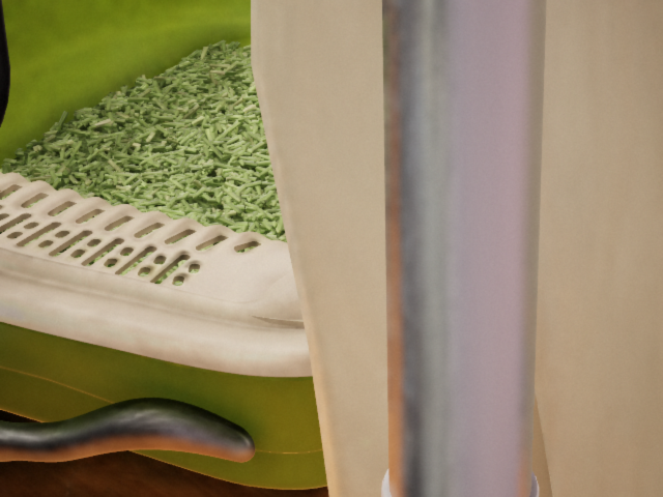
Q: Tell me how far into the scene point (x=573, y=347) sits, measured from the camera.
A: 58.3 cm
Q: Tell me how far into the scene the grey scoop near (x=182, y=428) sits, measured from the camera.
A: 75.5 cm
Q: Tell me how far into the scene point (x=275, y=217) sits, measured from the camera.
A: 91.6 cm
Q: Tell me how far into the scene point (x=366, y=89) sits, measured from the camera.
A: 58.4 cm
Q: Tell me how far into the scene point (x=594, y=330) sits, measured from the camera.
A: 58.2 cm
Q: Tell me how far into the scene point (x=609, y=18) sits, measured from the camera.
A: 54.2 cm
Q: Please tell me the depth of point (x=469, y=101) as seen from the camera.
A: 32.0 cm
